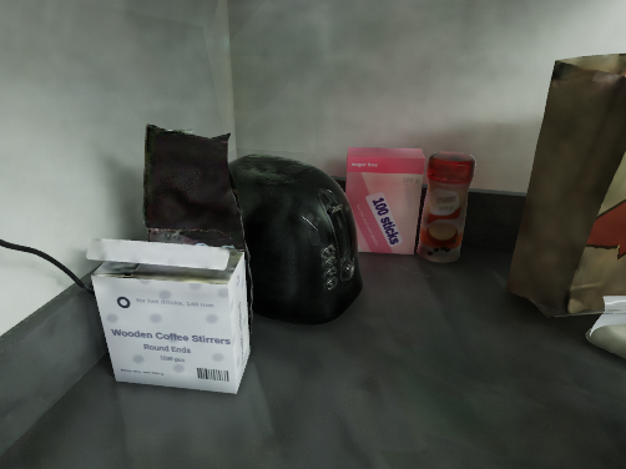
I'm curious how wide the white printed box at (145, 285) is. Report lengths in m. Roughly 0.160 m.
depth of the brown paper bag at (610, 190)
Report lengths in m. Roughly 0.473 m.
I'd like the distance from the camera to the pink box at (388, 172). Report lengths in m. Roughly 0.732 m.
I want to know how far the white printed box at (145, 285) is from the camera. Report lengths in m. Roughly 0.463 m.
